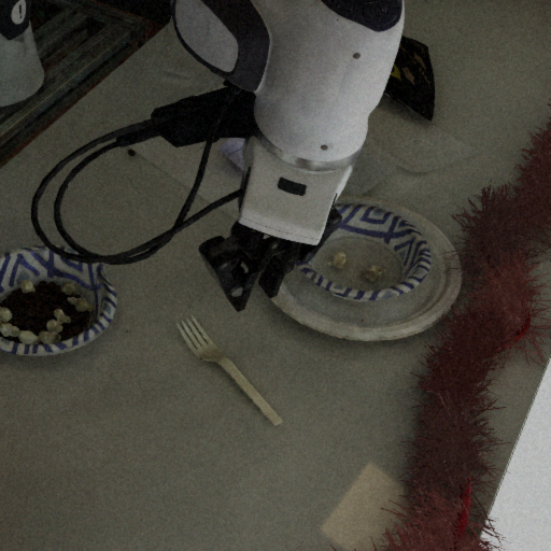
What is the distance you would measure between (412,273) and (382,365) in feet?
0.347

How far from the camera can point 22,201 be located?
1.179 meters

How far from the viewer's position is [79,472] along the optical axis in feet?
3.040

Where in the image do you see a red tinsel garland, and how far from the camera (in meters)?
(512,320), 1.052 meters

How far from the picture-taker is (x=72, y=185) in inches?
47.51

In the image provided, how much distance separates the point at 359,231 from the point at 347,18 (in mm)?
503

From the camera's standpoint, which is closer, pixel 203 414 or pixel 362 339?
pixel 203 414

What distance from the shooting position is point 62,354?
1.023 metres

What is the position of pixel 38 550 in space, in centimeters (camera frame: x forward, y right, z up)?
(86.8, -19.7, -22.8)

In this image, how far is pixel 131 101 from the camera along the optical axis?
1336 millimetres

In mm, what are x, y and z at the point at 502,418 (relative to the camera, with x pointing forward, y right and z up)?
(1016, 220, -138)

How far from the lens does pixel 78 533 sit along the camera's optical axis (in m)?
0.883

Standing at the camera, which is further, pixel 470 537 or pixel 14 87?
pixel 14 87

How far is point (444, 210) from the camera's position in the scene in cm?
123.6

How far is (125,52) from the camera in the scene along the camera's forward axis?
1511mm

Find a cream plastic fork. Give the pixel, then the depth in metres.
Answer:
(259, 401), 0.995 metres

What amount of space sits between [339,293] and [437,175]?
29.4 centimetres

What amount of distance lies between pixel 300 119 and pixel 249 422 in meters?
0.348

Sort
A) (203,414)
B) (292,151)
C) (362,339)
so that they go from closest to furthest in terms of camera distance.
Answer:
(292,151), (203,414), (362,339)
